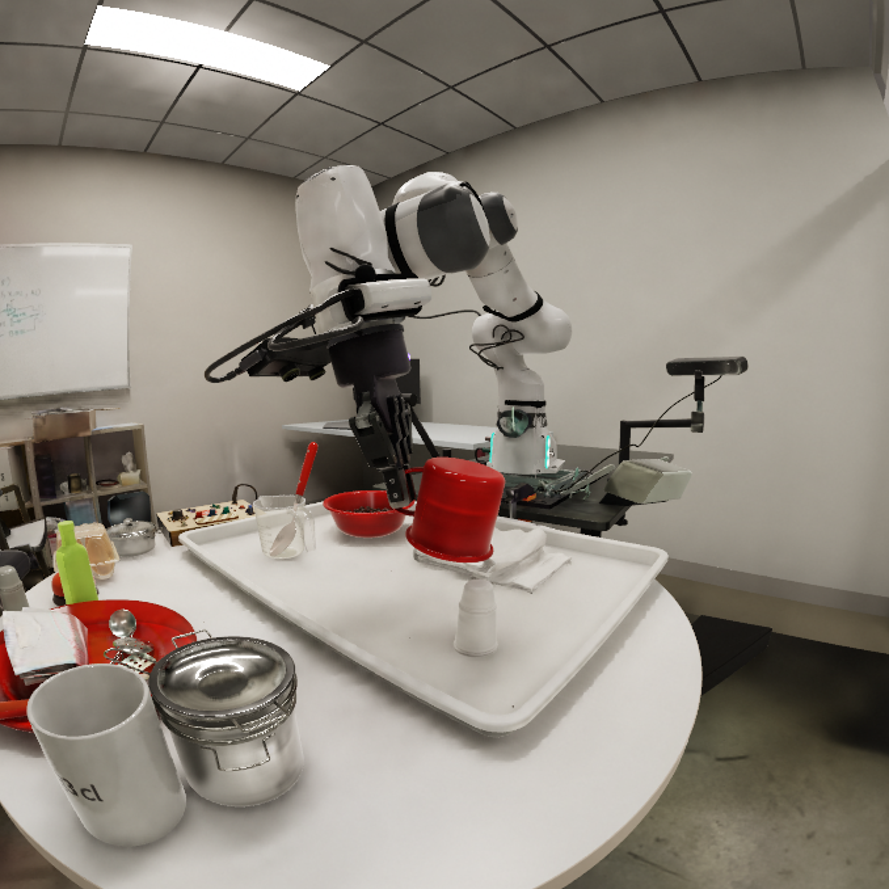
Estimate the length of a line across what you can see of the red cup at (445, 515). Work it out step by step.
Actual size ≈ 10.1 cm
Edges: (439, 558), (455, 458)
Size in the image = √((455 − 439)² + (558 − 458)²) = 101 px
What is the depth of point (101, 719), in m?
0.25
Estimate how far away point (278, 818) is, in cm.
23.6
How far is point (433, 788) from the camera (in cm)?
26.9
